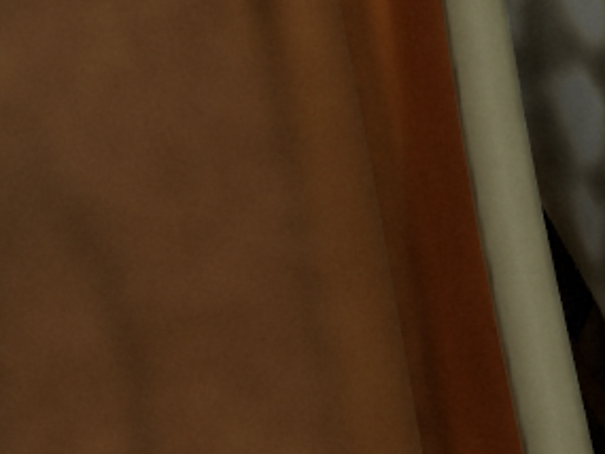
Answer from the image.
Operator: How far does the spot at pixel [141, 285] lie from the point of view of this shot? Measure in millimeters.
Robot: Maybe 102 millimeters.
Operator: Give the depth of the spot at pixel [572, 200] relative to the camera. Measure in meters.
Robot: Its depth is about 0.130 meters.
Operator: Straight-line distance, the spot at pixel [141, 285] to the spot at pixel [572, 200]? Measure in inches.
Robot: Just about 1.9 inches.
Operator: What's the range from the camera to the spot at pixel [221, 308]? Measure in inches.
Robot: That's 4.1 inches.
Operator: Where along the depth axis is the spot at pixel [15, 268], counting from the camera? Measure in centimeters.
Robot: Roughly 9.9 centimeters from the viewpoint.
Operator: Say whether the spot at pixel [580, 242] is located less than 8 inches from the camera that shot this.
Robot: Yes
